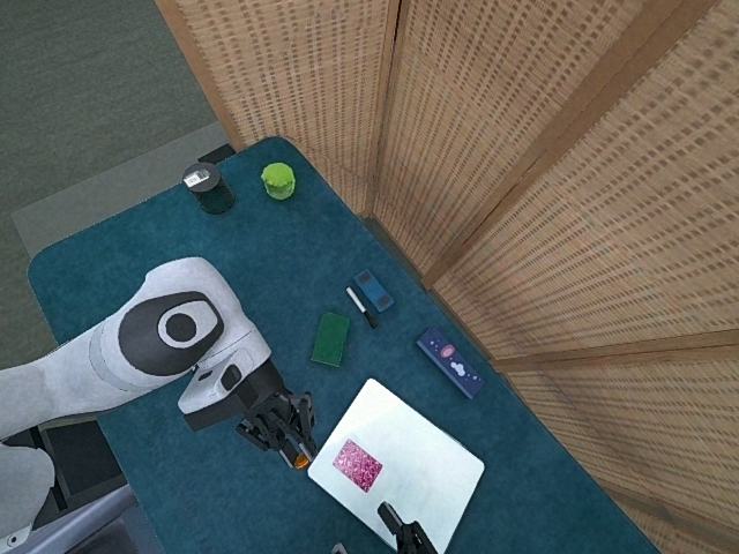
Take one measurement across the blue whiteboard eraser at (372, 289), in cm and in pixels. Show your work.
Real size: about 10.8 cm
Edges: (360, 273), (387, 309)
Size in pixels = sqrt((387 - 360)^2 + (309 - 273)^2) = 45 px
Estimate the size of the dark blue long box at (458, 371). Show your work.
Real size: about 16.3 cm
Edges: (423, 334), (477, 392)
Size in pixels = sqrt((477 - 423)^2 + (392 - 334)^2) = 79 px
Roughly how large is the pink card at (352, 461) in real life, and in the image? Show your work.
Real size: about 8.8 cm
Edges: (339, 451), (375, 479)
Size in pixels = sqrt((375 - 339)^2 + (479 - 451)^2) = 46 px
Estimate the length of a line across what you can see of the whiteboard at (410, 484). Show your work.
Real size: about 30.3 cm
Edges: (334, 426), (460, 522)
Size in pixels = sqrt((460 - 334)^2 + (522 - 426)^2) = 158 px
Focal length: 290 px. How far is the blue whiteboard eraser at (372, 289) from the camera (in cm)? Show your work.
Distance from the camera = focal length * real size / size in pixels = 290 * 10.8 / 45 = 69.6 cm
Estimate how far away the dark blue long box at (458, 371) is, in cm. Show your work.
Distance from the camera = focal length * real size / size in pixels = 290 * 16.3 / 79 = 59.8 cm
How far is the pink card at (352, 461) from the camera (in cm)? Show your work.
Distance from the camera = focal length * real size / size in pixels = 290 * 8.8 / 46 = 55.5 cm
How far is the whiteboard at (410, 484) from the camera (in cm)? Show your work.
Distance from the camera = focal length * real size / size in pixels = 290 * 30.3 / 158 = 55.6 cm
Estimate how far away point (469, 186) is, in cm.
84.7
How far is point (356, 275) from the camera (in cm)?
71.9
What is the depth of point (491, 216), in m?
0.835
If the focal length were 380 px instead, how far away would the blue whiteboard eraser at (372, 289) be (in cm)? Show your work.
Distance from the camera = focal length * real size / size in pixels = 380 * 10.8 / 45 = 91.2 cm
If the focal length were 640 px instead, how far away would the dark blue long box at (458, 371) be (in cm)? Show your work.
Distance from the camera = focal length * real size / size in pixels = 640 * 16.3 / 79 = 132.1 cm
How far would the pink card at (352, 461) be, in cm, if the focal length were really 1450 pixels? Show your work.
Distance from the camera = focal length * real size / size in pixels = 1450 * 8.8 / 46 = 277.4 cm
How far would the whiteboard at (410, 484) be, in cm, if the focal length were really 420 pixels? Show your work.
Distance from the camera = focal length * real size / size in pixels = 420 * 30.3 / 158 = 80.5 cm
